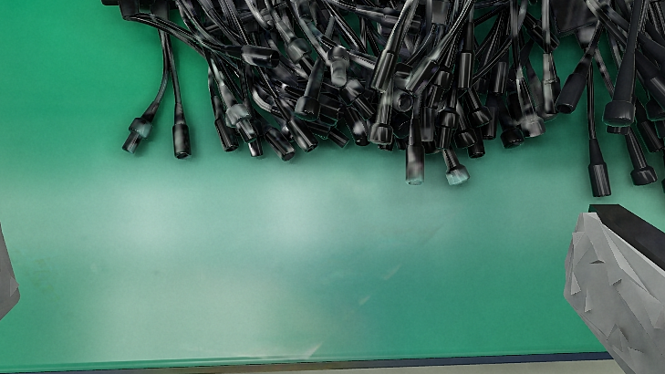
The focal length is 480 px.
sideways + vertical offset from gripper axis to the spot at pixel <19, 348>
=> 19 centimeters left, 18 centimeters down
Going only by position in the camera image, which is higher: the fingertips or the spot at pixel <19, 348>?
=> the fingertips
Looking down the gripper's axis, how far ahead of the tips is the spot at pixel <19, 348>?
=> 19 centimeters
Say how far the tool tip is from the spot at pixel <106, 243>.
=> 29 centimeters
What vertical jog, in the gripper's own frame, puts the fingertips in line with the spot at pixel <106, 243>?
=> 12 centimeters down
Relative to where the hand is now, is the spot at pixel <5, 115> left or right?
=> left
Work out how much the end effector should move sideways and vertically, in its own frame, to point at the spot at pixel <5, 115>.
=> 22 centimeters left, 4 centimeters down
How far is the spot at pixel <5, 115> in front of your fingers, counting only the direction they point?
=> 27 centimeters
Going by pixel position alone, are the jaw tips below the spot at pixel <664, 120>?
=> yes
